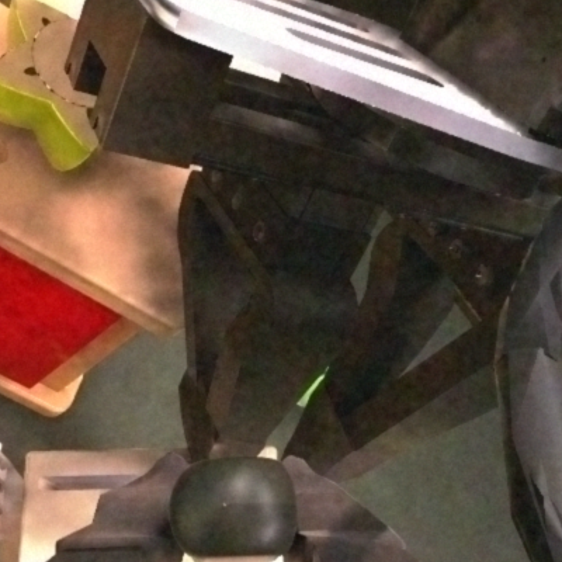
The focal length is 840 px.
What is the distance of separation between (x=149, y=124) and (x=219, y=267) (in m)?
0.061

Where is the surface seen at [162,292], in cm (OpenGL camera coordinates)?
(-3.6, -0.4, -25.1)

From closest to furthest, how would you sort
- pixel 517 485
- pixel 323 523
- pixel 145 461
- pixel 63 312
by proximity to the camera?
pixel 517 485
pixel 323 523
pixel 145 461
pixel 63 312

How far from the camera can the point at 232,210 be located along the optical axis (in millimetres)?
167

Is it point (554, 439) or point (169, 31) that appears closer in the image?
point (554, 439)

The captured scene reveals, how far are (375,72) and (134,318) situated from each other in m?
0.137

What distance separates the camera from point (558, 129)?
5.43 inches

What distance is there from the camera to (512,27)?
0.144m

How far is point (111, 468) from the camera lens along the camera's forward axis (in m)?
0.217

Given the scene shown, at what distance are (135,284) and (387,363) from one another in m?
0.077

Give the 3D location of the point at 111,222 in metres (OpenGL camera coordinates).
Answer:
(-0.051, 0.018, -0.249)

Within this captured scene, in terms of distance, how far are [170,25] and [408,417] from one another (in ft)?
0.377

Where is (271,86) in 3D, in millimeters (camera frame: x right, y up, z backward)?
(-2, 39, -168)

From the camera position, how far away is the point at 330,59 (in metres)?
0.128

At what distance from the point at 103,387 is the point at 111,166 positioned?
0.404 feet

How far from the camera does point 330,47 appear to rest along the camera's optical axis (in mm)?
143

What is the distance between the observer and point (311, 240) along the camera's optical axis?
0.505ft

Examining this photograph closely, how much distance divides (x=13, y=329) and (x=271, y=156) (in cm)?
16.8

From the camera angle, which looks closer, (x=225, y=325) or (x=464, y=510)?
(x=225, y=325)

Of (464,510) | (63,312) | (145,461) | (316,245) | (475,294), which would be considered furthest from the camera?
(464,510)

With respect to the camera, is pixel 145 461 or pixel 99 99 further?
pixel 145 461

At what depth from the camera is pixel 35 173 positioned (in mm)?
240

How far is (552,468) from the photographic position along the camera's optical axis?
6.0 cm
